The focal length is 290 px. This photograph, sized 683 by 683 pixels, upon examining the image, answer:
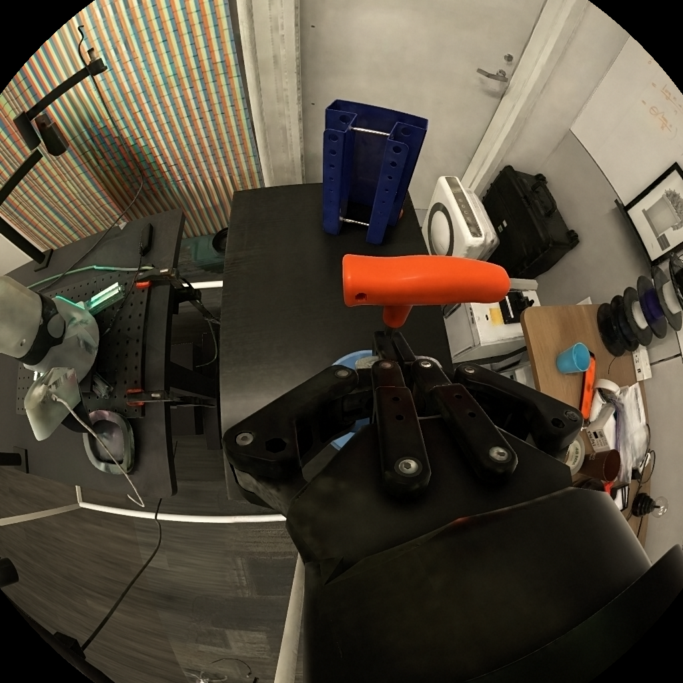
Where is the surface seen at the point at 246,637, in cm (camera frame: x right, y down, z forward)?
(-50.7, 158.2, 90.5)

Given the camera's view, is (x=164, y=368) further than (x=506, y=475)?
Yes

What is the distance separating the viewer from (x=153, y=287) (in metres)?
0.486

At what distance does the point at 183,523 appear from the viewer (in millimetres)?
1091

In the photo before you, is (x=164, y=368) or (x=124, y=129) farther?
(x=124, y=129)

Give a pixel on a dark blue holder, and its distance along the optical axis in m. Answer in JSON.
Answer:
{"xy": [388, 157], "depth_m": 0.273}

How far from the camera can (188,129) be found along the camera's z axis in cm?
74.2

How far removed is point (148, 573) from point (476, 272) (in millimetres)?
1906

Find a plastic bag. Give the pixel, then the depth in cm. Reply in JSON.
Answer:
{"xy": [626, 442], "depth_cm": 50.2}

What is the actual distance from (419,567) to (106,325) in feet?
2.093

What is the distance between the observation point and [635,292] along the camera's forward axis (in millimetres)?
604

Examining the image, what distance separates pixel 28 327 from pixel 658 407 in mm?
1703

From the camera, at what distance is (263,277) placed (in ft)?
1.334

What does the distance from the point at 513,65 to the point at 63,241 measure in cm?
241.5

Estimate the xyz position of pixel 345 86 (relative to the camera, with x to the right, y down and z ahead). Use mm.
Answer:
(15, -1017, 843)

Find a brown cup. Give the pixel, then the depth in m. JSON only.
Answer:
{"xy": [593, 466], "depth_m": 0.491}

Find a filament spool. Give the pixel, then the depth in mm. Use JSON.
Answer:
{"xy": [627, 338], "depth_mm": 618}

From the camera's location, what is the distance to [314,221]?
1.443ft

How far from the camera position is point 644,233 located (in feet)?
1.925

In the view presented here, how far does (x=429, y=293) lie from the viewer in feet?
0.359

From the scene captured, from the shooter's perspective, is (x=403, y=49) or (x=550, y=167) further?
(x=550, y=167)
